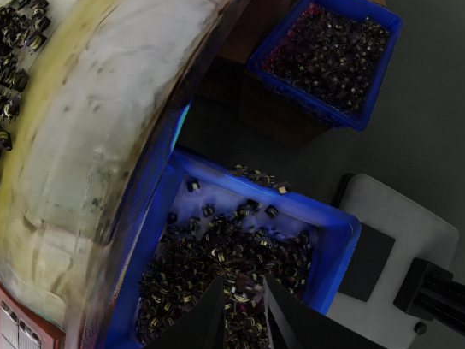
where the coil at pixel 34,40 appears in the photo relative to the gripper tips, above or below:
above
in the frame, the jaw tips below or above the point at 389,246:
below
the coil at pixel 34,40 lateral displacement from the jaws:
16 cm left
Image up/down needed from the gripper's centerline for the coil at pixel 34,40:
up
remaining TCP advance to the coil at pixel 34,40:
7 cm
